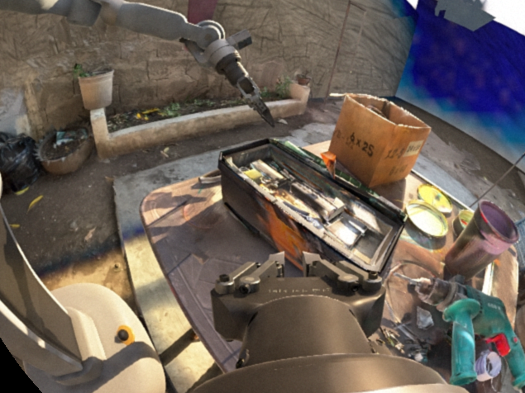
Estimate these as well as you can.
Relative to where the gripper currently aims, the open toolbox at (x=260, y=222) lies 4.8cm to the left and 1.0cm up.
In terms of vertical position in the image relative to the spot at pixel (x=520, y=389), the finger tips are further up.
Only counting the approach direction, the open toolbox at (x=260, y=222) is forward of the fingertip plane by 14.9cm.
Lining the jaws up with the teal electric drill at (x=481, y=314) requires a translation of 30.8cm to the right and 15.1cm down.
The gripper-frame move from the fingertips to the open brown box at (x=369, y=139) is 19.9cm to the right, 18.5cm up and 30.0cm forward.
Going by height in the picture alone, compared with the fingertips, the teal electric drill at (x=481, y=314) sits lower.
